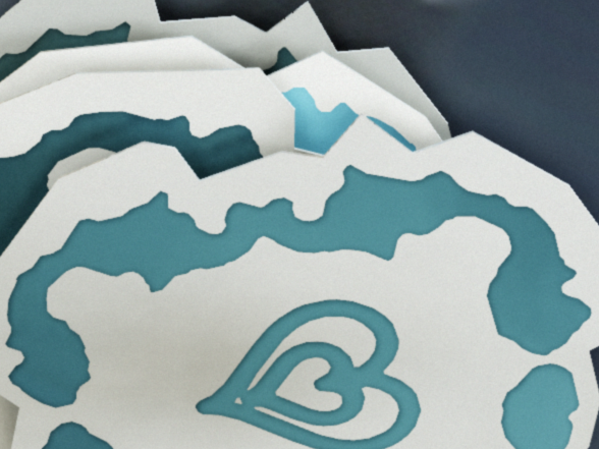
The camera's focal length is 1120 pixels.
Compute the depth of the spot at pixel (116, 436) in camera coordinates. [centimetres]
11.4

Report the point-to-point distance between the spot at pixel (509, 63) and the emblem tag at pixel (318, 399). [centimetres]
3.7

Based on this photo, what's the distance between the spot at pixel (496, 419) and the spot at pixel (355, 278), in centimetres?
2.2

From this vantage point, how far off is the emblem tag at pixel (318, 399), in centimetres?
11.1

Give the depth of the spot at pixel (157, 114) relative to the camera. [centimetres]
9.7

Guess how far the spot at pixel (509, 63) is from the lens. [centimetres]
10.3

